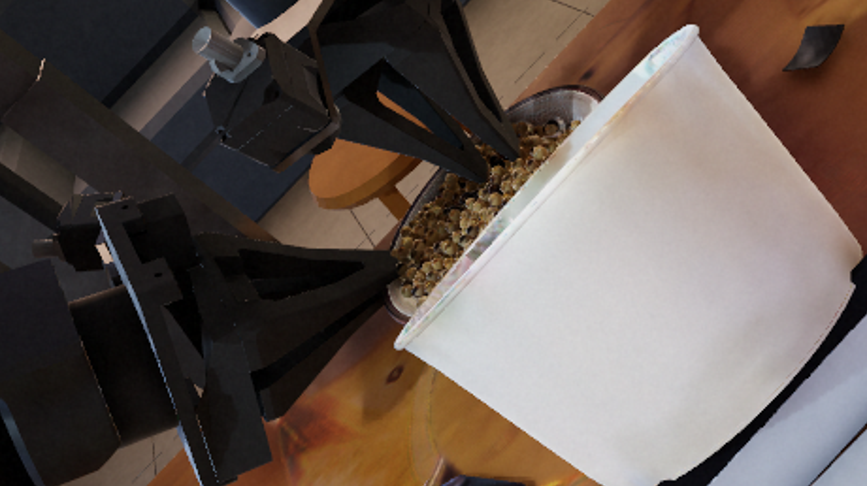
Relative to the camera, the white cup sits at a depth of 23 centimeters.
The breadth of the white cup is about 10 centimeters.
